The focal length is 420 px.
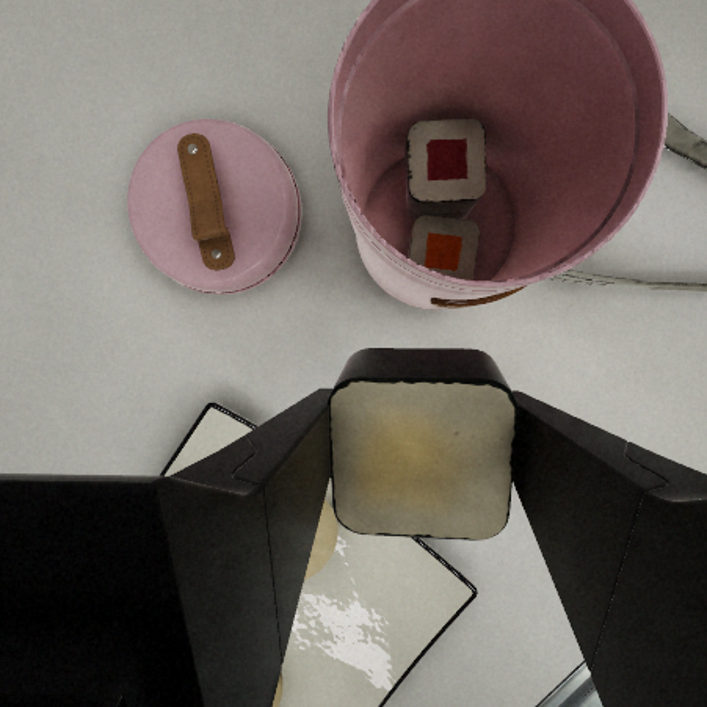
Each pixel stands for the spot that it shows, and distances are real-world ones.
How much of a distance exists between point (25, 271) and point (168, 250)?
0.116 m

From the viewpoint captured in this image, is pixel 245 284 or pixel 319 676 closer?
pixel 245 284

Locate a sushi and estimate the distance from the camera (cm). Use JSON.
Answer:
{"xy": [394, 449], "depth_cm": 9.5}

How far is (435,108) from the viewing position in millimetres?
218

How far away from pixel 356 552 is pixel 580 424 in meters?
0.248

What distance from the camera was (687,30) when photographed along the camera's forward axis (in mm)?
260

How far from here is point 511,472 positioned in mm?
93

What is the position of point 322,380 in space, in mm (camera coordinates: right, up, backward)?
(-21, -19, -295)

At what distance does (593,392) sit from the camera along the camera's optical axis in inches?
11.05

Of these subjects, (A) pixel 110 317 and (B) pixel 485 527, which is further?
(A) pixel 110 317

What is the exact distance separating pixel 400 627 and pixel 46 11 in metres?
0.477

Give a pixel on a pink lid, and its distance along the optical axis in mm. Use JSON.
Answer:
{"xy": [188, 179], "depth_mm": 265}

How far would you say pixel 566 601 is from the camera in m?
0.075

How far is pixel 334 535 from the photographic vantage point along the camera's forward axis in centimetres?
26.9

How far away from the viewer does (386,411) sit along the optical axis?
9.2 cm

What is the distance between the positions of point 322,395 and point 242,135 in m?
0.226

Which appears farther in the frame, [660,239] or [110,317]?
[110,317]

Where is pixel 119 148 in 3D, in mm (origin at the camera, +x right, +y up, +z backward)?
(-157, 139, -295)

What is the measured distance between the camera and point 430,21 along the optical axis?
0.150m
